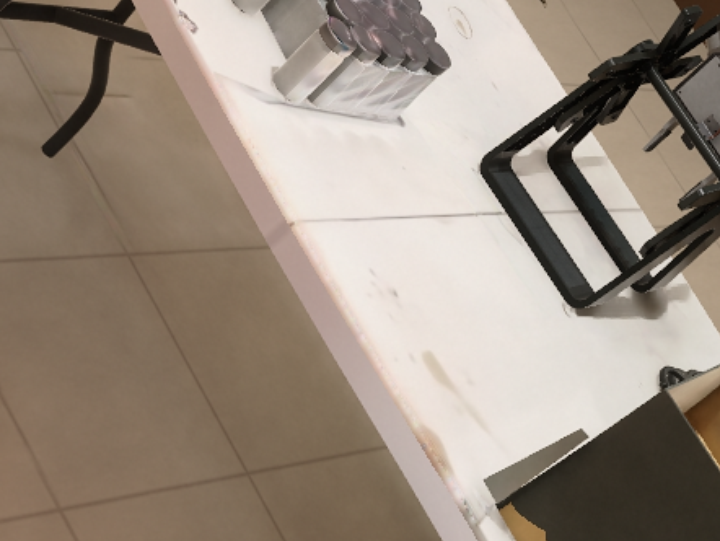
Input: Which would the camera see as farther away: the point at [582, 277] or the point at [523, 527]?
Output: the point at [582, 277]
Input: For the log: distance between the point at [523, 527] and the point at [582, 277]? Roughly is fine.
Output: 0.5 m
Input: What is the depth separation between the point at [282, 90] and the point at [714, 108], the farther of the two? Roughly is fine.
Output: 0.4 m
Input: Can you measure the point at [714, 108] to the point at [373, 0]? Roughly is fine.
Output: 0.6 m
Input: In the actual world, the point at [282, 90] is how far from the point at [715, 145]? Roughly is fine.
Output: 0.7 m
